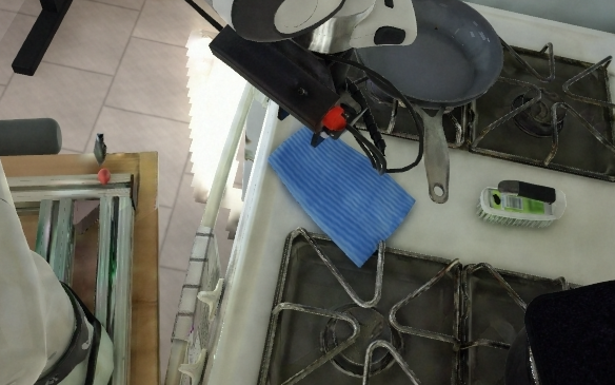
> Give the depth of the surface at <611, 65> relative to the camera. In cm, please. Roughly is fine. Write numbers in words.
ninety-six centimetres
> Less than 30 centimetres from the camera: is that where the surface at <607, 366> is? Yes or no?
no
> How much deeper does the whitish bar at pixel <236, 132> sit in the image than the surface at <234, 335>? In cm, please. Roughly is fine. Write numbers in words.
thirty-one centimetres
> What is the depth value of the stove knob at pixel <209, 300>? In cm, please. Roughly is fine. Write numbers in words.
seventy-three centimetres
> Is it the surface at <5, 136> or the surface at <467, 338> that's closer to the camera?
the surface at <467, 338>
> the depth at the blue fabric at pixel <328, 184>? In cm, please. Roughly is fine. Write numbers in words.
seventy-eight centimetres
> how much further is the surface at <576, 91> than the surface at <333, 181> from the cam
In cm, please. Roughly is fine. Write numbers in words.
seventeen centimetres
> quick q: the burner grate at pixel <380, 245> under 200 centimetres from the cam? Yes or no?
yes
